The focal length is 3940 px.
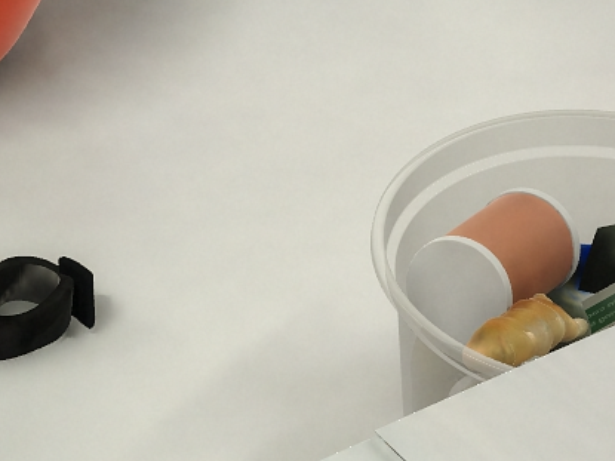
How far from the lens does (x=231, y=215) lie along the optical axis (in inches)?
44.25

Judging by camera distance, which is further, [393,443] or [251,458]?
[251,458]

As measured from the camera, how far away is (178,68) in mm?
1178

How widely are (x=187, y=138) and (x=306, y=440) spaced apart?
0.14 metres

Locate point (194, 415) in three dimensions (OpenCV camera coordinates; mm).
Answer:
(-30, 50, 1056)

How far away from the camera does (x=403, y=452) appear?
83.9cm

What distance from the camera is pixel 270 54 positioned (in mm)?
1186

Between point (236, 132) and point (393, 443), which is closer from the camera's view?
point (393, 443)

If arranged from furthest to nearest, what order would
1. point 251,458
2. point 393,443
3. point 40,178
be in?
1. point 40,178
2. point 251,458
3. point 393,443

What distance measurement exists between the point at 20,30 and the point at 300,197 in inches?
3.97

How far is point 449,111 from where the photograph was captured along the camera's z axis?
3.829 ft

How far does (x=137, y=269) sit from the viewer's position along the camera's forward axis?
3.620ft

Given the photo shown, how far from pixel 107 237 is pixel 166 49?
0.09 m

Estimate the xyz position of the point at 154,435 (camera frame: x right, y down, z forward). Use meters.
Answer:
(-0.041, 0.054, 1.049)

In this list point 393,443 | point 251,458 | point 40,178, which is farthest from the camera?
point 40,178

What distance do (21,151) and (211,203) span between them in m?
0.06

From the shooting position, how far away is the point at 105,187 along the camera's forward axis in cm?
113.2

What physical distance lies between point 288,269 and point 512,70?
0.389 feet

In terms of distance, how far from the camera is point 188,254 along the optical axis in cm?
111.0

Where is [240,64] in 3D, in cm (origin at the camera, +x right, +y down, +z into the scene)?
(-2.0, -5.0, 118.1)

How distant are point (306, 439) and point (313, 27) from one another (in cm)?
18.8

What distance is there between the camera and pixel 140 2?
1.20m
